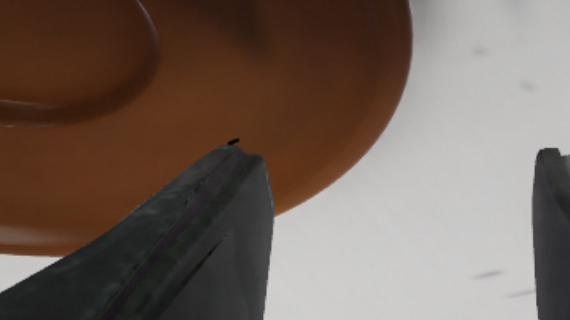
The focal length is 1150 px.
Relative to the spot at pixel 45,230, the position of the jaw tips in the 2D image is higher.
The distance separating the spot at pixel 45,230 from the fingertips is 8.6 centimeters.
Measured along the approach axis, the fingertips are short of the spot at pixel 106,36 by 2.4 centimeters.
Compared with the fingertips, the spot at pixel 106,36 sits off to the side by 4.2 centimeters to the left.
